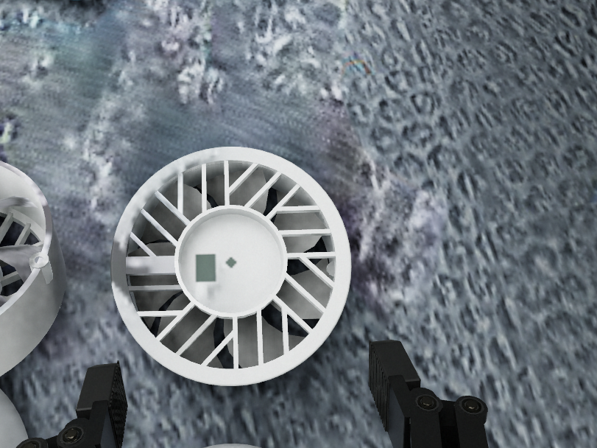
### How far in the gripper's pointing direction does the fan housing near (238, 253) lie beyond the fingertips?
3.0 centimetres forward.

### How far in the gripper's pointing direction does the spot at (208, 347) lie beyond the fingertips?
2.3 centimetres forward.

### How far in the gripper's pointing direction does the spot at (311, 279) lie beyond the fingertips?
3.5 centimetres forward.

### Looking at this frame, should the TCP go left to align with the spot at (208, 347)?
yes

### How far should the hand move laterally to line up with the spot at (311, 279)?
2.5 centimetres right, approximately.

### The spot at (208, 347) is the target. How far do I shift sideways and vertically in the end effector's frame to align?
It's 1.1 centimetres left and 1.1 centimetres down in the gripper's frame.

